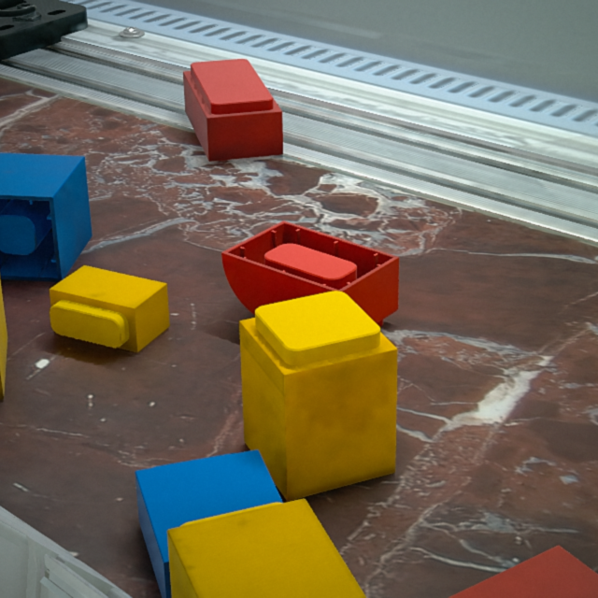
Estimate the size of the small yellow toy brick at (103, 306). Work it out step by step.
Real span ≈ 3.8 cm
Edges: (49, 295), (169, 321)
Apparent span = √((169 − 49)² + (321 − 295)²) = 123 px
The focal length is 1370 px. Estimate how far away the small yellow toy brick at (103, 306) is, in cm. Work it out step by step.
Distance = focal length × real span ÷ apparent span = 1370 × 3.8 ÷ 123 = 42.3 cm
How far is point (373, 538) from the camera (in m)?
0.346
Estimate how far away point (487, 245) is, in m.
0.502
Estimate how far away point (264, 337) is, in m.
0.359
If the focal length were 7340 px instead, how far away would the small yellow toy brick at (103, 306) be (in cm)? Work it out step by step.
Distance = focal length × real span ÷ apparent span = 7340 × 3.8 ÷ 123 = 226.8 cm
